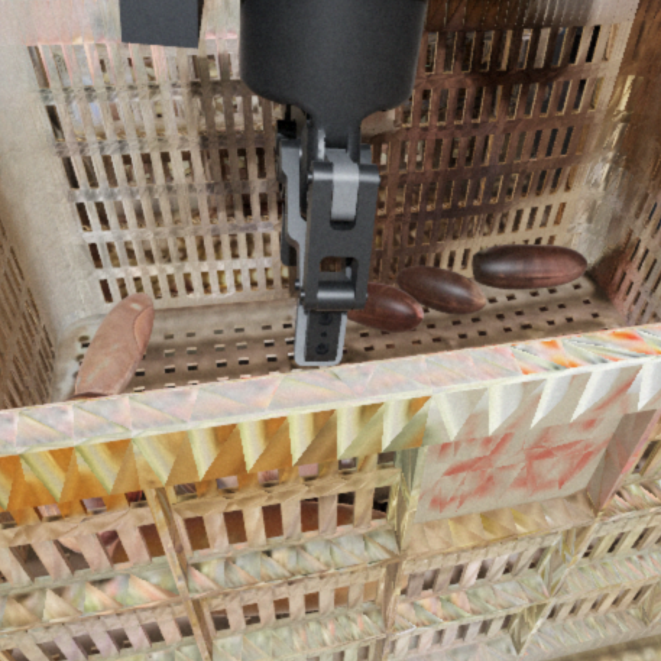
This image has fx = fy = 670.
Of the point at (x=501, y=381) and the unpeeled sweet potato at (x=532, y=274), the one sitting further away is the unpeeled sweet potato at (x=532, y=274).
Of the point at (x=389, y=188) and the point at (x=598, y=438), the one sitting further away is the point at (x=389, y=188).
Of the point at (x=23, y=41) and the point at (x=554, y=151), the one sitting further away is the point at (x=554, y=151).
